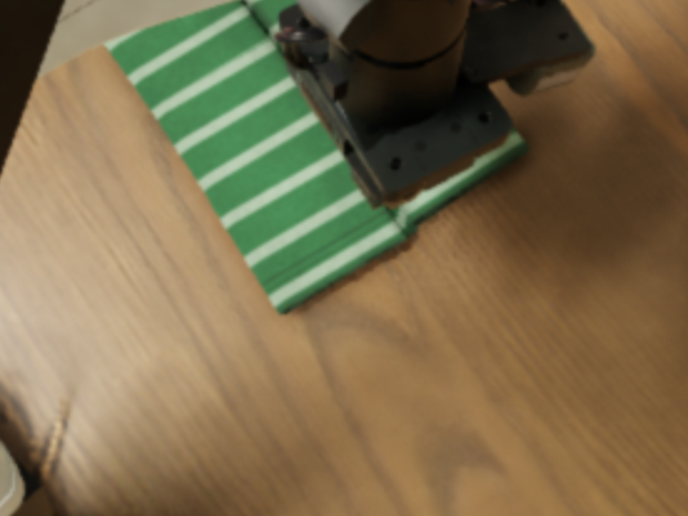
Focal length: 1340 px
<question>The surface at (130, 16) and the surface at (282, 262): how much farther off is the second one?
Options: 38.5 centimetres | 26.6 centimetres</question>
<answer>38.5 centimetres</answer>
<question>The surface at (444, 83) and the surface at (118, 208): how much farther off is the second one?
Options: 3.5 centimetres | 17.6 centimetres | 6.0 centimetres | 10.3 centimetres</question>
<answer>17.6 centimetres</answer>
<question>The surface at (347, 68) and the surface at (567, 512): how much farther off is the second one?
Options: 27.3 centimetres | 3.1 centimetres | 13.1 centimetres | 6.3 centimetres</question>
<answer>13.1 centimetres</answer>
